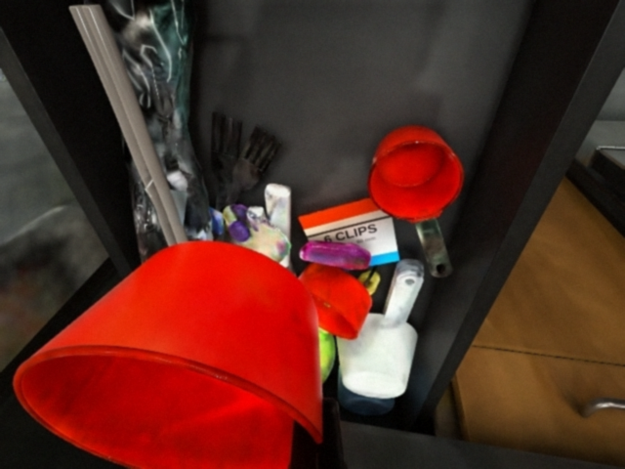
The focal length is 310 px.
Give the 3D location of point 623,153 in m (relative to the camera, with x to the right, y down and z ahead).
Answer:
(0.624, -0.162, 0.620)

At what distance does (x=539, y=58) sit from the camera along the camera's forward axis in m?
0.153

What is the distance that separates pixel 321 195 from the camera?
0.845 ft

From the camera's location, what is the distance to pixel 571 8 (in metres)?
0.132

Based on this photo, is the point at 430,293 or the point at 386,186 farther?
the point at 430,293

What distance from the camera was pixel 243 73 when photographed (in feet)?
0.679

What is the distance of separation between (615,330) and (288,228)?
1.507 ft

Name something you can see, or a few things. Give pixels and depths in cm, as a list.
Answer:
- small red measuring cup [421, 168]: 22.4 cm
- black fork [226, 160]: 24.7 cm
- white cup [363, 373]: 28.9 cm

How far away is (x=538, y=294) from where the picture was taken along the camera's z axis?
45.1 cm

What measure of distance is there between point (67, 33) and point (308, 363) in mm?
220

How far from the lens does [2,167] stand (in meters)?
0.279

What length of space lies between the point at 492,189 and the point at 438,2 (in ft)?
0.361

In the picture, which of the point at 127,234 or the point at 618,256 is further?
the point at 618,256

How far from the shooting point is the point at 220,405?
5.54 inches

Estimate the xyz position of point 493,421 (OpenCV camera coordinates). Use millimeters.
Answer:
(188, 194, 321)

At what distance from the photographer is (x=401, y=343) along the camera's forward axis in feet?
0.997

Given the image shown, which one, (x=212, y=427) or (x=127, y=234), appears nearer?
(x=212, y=427)

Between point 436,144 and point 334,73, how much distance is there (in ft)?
0.260
